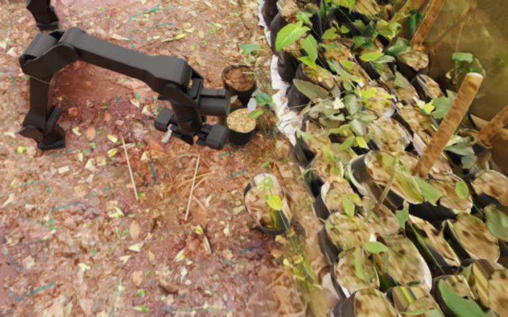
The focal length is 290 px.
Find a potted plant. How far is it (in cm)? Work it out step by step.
Pixel: (344, 226)
Opposite edges: (343, 210), (362, 279)
Size in the image = √((362 - 343)² + (279 - 210)²) = 72 px
True size ≈ 16.7 cm
Depth = focal length · true size / size in the image = 290 · 16.7 / 72 = 67.3 cm
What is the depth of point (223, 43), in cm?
115.9
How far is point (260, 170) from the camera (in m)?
0.92
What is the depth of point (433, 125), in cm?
88.2
